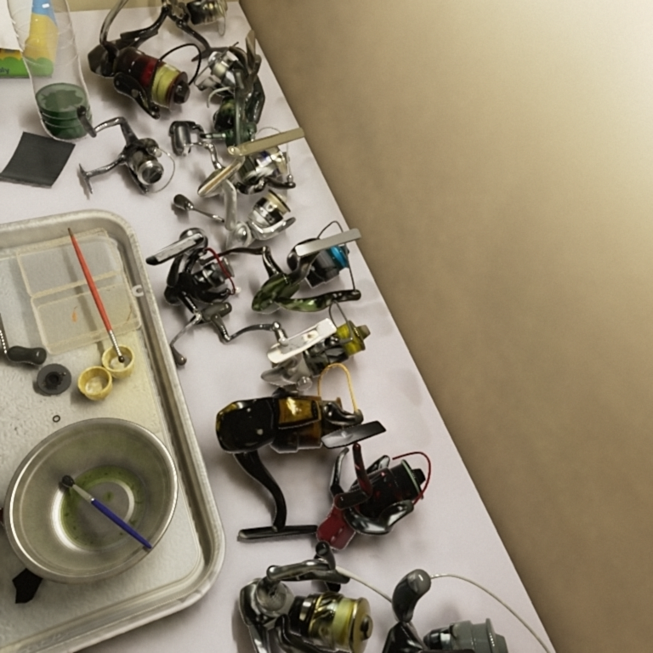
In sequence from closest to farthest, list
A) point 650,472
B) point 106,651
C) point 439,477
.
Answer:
point 650,472 → point 106,651 → point 439,477

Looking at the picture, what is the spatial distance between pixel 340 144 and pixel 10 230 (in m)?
0.387

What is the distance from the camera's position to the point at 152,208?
0.677 meters

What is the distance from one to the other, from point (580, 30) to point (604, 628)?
16.64 inches

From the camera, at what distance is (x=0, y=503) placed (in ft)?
1.581

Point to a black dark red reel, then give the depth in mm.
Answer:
[370,498], 493 mm

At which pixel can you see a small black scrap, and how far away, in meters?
(25, 581), 0.453 meters

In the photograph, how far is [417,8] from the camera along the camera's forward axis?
1.522 feet

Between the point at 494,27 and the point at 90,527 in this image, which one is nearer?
the point at 494,27

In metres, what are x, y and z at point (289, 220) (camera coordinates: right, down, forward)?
(-0.043, -0.123, 0.645)

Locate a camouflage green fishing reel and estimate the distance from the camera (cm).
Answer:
(324, 267), 60.8 cm

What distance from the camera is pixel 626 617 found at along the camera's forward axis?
39.9 cm

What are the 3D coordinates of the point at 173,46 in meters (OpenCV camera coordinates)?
(-0.233, -0.427, 0.843)

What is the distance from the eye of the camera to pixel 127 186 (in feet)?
2.259

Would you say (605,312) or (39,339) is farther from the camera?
(39,339)

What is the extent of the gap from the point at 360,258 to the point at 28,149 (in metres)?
0.438

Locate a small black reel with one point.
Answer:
[185, 292]

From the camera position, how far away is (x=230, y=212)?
62.5cm

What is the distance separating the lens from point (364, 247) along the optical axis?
26.85 inches

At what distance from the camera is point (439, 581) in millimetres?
507

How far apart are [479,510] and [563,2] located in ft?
1.420
